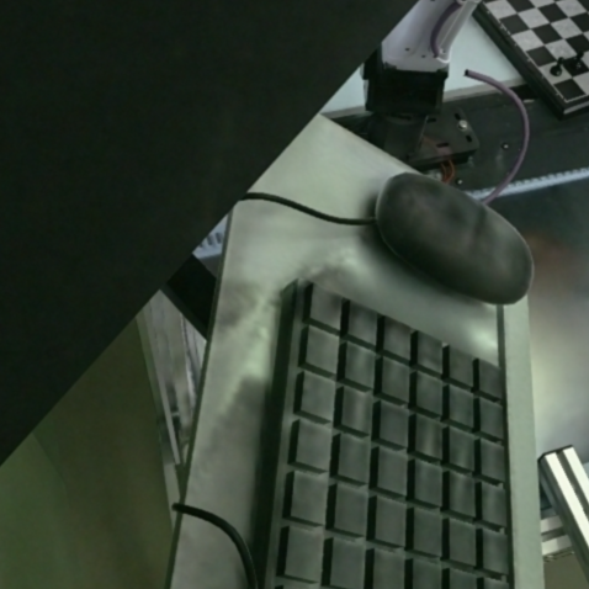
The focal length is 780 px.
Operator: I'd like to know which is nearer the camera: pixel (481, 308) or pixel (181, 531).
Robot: Closer: pixel (181, 531)
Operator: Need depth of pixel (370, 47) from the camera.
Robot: That's 304 millimeters.
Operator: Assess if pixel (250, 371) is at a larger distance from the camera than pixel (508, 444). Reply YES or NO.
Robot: NO
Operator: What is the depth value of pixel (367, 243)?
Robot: Maybe 406 millimeters.
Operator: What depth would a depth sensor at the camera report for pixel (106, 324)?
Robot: Approximately 212 millimeters.
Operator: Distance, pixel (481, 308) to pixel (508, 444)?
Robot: ~80 millimeters
